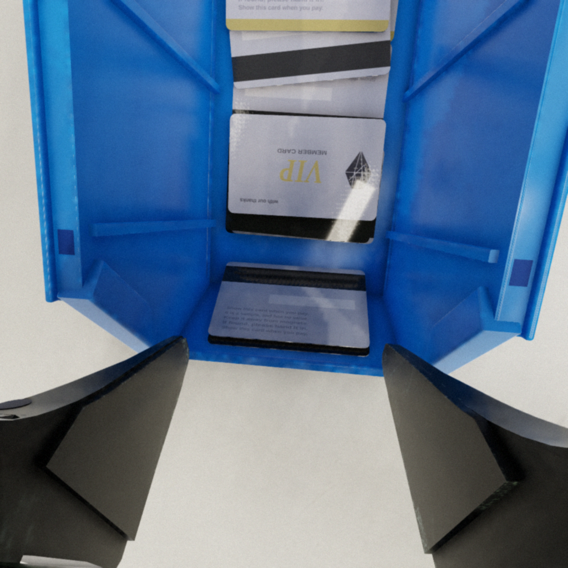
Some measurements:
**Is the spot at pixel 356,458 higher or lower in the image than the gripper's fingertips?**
Lower.

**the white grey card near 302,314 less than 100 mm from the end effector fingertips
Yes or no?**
Yes.

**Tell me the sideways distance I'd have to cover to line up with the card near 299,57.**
Right: 4 mm.

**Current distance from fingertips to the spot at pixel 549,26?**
126 mm.

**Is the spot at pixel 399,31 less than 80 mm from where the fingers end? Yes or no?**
No.

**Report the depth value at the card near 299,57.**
188 mm.

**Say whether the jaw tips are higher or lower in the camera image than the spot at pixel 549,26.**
Lower.

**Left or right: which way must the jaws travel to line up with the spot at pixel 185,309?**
Left.

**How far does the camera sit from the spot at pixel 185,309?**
193 mm.

